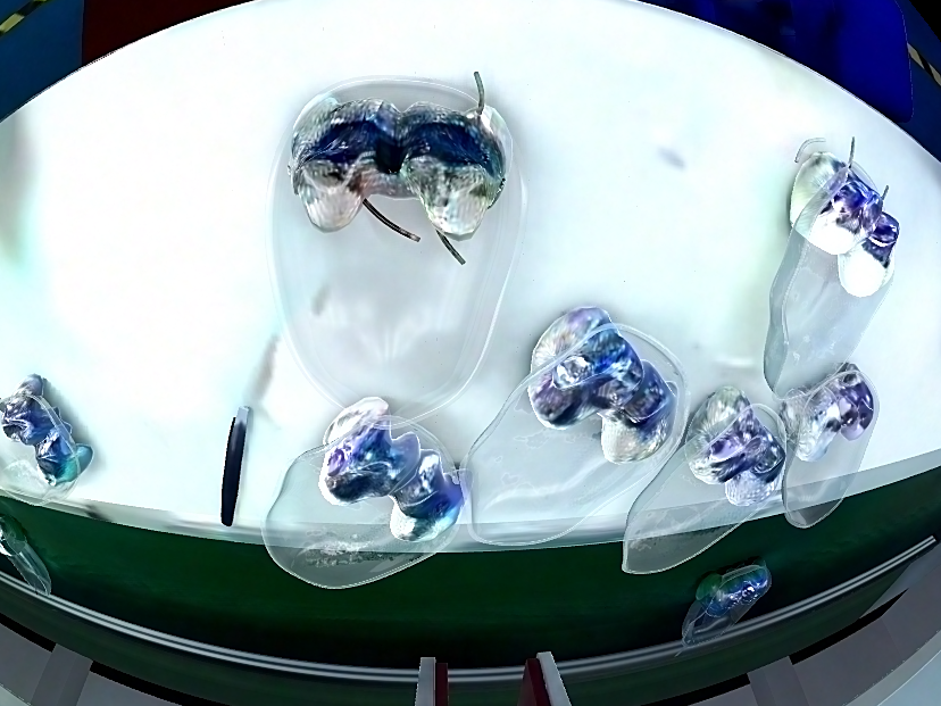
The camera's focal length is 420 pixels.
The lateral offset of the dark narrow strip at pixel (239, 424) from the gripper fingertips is 13.8 cm left.
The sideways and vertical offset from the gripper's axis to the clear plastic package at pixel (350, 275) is 5.5 cm left and 11.0 cm up.
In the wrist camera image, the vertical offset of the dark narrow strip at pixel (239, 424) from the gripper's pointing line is 2.4 cm up.
